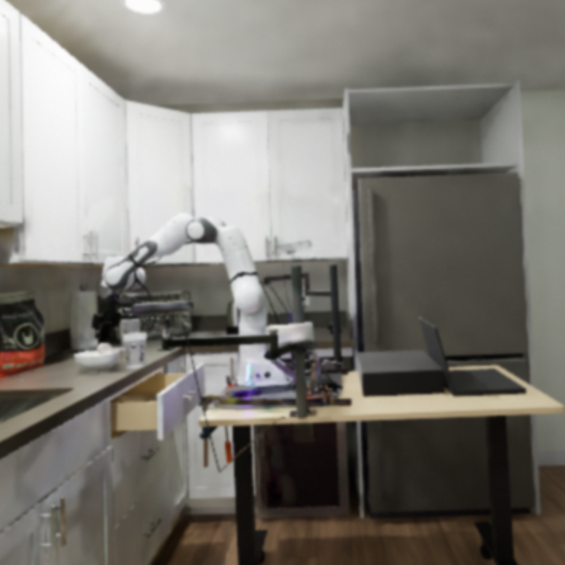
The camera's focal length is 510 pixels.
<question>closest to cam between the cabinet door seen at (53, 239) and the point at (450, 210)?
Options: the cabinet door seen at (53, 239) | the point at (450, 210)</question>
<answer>the cabinet door seen at (53, 239)</answer>
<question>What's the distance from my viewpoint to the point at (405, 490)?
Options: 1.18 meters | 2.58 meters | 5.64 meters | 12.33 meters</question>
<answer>2.58 meters</answer>
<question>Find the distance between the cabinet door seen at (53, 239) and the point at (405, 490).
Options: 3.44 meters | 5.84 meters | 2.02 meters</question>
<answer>2.02 meters</answer>
